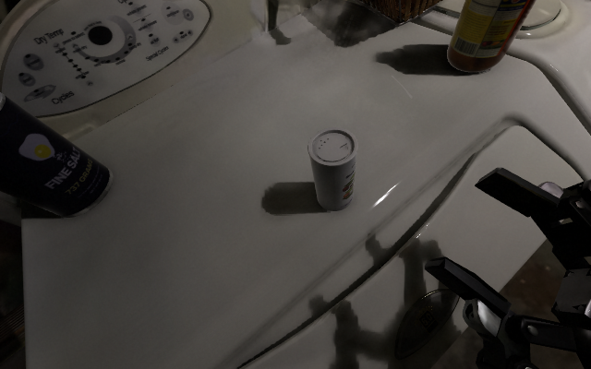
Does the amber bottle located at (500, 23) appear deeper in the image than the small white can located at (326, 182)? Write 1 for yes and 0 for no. 1
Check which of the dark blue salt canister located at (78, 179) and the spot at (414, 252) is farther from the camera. The dark blue salt canister located at (78, 179) sits farther back.
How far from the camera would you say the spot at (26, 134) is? The depth is 0.247 meters.
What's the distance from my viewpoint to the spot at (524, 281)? The depth is 0.957 meters.
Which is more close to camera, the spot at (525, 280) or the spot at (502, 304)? The spot at (502, 304), I think.
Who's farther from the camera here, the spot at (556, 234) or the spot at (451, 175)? It's the spot at (451, 175).
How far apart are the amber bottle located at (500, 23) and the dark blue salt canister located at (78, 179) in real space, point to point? My estimate is 0.536 meters.
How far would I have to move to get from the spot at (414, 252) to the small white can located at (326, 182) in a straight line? Around 0.122 meters.
